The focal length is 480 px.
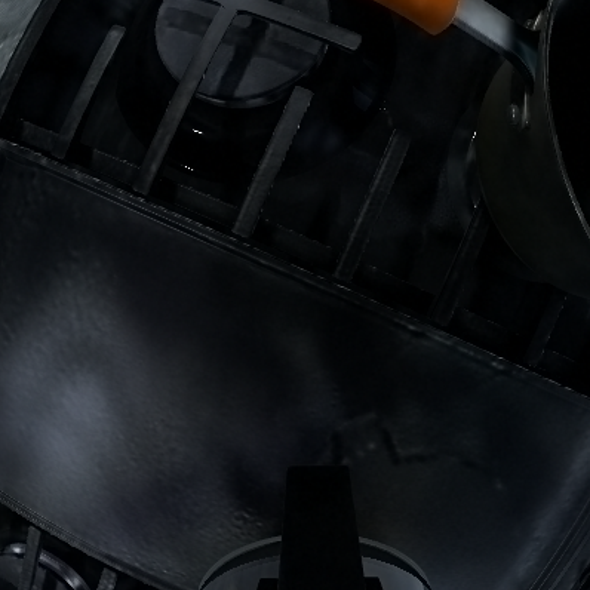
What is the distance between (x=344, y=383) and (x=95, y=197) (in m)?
0.173

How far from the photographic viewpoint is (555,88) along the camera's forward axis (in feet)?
0.740

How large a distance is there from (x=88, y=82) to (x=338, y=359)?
21.4cm

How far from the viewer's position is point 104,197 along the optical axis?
250 mm

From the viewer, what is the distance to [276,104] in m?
0.285

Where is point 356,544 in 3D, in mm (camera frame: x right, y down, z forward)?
(19, 79, 136)

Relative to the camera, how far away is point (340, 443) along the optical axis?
25.6 cm

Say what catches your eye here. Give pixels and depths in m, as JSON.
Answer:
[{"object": "stove grate", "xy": [17, 76], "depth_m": 0.242}]

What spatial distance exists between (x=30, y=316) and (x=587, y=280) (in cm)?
29.2

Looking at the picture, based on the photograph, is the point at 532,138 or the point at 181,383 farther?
the point at 181,383

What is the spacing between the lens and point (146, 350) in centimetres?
25.6

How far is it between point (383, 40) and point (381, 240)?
0.140 metres

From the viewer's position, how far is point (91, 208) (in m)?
0.251

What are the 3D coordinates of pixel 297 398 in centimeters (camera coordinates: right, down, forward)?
(0.1, 5.6, 25.4)

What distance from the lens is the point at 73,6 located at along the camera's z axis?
263 millimetres

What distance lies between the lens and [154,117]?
29.6 centimetres

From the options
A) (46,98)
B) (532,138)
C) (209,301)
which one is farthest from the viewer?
(46,98)

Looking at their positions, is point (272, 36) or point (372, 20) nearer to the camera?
point (272, 36)
